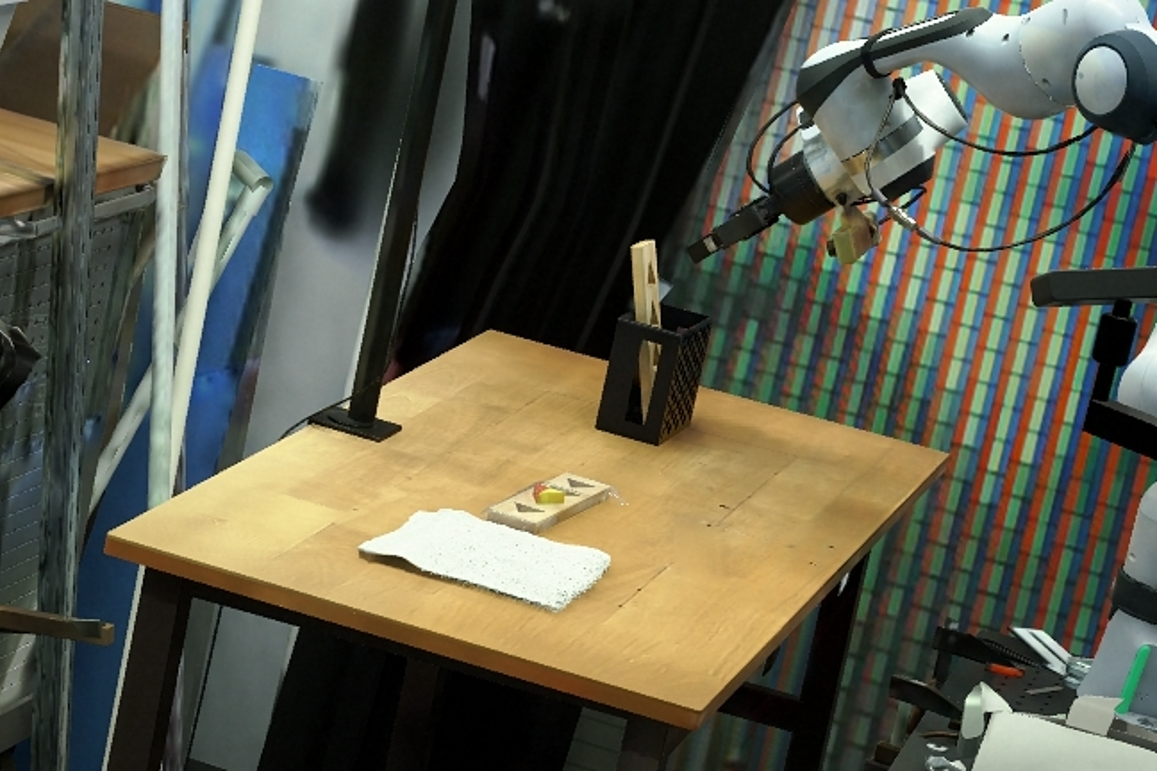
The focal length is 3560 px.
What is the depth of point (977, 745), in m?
3.313
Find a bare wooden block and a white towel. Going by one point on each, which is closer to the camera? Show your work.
Bare wooden block: at (645, 307), depth ≈ 409.4 cm
White towel: at (454, 552), depth ≈ 351.4 cm
Compare the depths: 351.4 < 409.4
Closer: white towel
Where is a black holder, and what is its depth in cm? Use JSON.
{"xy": [668, 375], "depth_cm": 406.2}
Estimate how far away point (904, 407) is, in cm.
457.0
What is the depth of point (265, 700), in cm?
519.9
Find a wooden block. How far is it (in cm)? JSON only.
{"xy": [516, 509], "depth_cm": 365.9}
